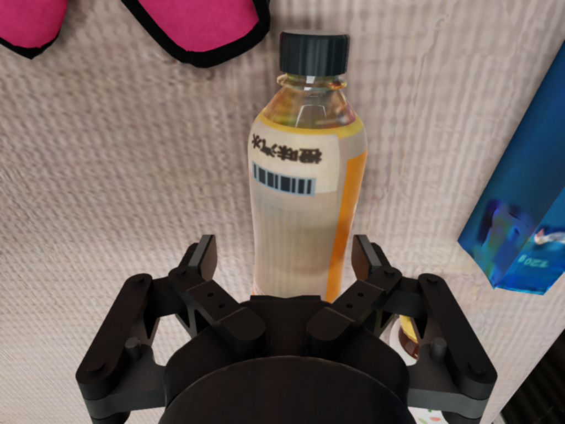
Between pixel (86, 410) and pixel (245, 77), the nearer to the camera turns out to be pixel (245, 77).
When pixel (104, 177) and pixel (218, 306) are compared by distance to the camera, the closer is pixel (218, 306).
From where the picture was taken, pixel (379, 258) is about 17.3 centimetres away.
